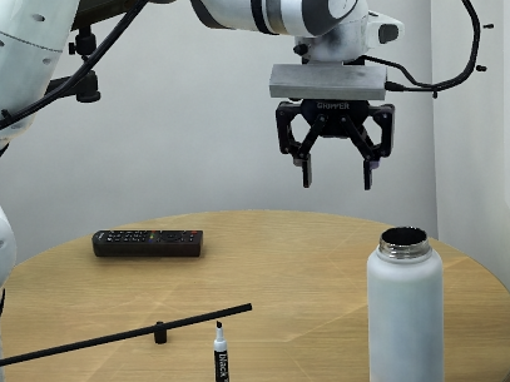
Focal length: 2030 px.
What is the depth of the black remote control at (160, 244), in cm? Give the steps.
Actual span: about 15.9 cm
Edge pixels: (92, 244), (202, 244)
Span in pixels = 202 - 92 = 110 px
Distance from the camera = focal length * actual span / span in pixels = 2030 * 15.9 / 110 = 293.4 cm
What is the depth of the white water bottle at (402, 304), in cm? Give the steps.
Actual span: about 8.9 cm
Edge pixels: (368, 304), (443, 304)
Span in pixels = 443 - 368 = 75 px
Distance from the camera = focal length * actual span / span in pixels = 2030 * 8.9 / 75 = 240.9 cm
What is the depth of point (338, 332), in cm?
268.5
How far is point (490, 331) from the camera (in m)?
2.671
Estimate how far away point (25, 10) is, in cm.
183.0
